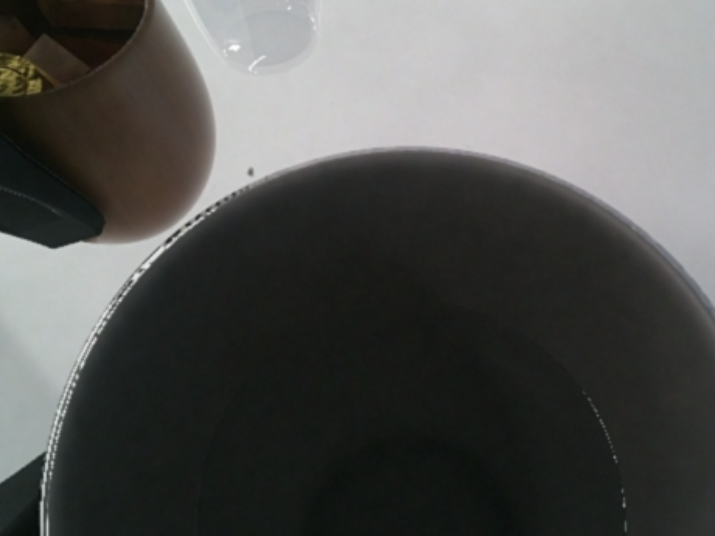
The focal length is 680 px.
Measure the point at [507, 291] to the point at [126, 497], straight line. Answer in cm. Roughly 7.0 cm.
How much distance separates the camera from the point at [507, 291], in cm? Somewhere near 12.2 cm.
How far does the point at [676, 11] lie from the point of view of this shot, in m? Estimated at 0.407 m.
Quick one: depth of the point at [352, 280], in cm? Estimated at 12.7 cm.
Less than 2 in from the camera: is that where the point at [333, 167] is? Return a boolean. False
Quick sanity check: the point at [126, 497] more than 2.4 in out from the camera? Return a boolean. True
